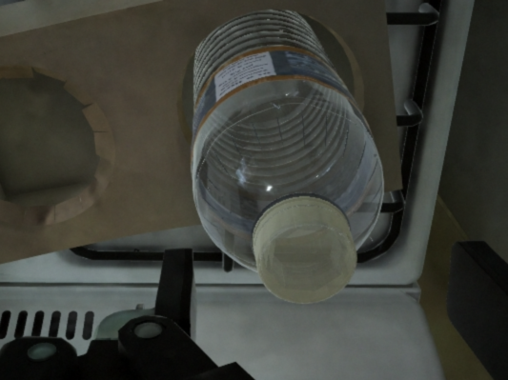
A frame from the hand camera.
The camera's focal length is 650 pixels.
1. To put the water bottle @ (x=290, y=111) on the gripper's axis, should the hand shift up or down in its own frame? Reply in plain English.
For pointing at the water bottle @ (x=290, y=111), the required vertical shift in the tool frame is up.
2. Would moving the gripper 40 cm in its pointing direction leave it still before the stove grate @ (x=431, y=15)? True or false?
False.
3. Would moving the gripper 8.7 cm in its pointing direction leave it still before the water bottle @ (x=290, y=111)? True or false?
False.
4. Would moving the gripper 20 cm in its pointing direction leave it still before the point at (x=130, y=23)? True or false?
False.
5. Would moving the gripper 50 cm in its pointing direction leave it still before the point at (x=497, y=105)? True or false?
False.
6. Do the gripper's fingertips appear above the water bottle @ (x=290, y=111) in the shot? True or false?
False.
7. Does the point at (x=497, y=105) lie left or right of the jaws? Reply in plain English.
The side of the gripper that the point at (x=497, y=105) is on is the right.
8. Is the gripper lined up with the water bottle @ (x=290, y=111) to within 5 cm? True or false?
True.
